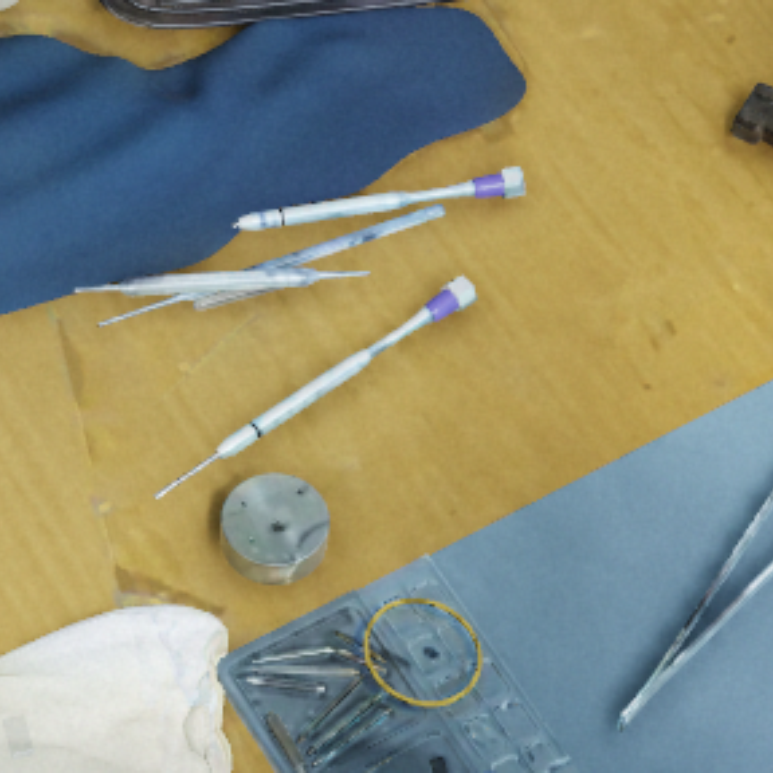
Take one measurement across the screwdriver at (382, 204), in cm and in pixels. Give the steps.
Real size: about 8.3 cm
Edge pixels: (244, 229), (522, 180)
Apparent size = sqrt((522 - 244)^2 + (229 - 180)^2) = 282 px
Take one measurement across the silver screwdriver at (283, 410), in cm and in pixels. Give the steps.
Real size: about 11.2 cm
Edge pixels: (155, 496), (472, 285)
Apparent size = sqrt((472 - 155)^2 + (496 - 285)^2) = 381 px
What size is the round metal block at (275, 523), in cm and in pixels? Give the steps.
Real size: about 3.1 cm
Edge pixels: (275, 472), (275, 584)
Apparent size = 584 - 472 = 112 px
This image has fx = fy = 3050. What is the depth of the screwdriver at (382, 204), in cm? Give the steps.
Depth = focal length * real size / apparent size = 3050 * 8.3 / 282 = 89.8 cm
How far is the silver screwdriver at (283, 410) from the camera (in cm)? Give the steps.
Depth = focal length * real size / apparent size = 3050 * 11.2 / 381 = 89.7 cm
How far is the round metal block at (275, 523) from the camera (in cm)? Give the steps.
Depth = focal length * real size / apparent size = 3050 * 3.1 / 112 = 84.4 cm
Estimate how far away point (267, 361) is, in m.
0.861
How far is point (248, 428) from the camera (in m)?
0.841
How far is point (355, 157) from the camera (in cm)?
89.9
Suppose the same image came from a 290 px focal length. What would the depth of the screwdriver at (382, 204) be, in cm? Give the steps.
Depth = focal length * real size / apparent size = 290 * 8.3 / 282 = 8.5 cm
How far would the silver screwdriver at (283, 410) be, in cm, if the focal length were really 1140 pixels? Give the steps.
Depth = focal length * real size / apparent size = 1140 * 11.2 / 381 = 33.5 cm
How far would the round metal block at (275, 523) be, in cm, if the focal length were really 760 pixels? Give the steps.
Depth = focal length * real size / apparent size = 760 * 3.1 / 112 = 21.0 cm
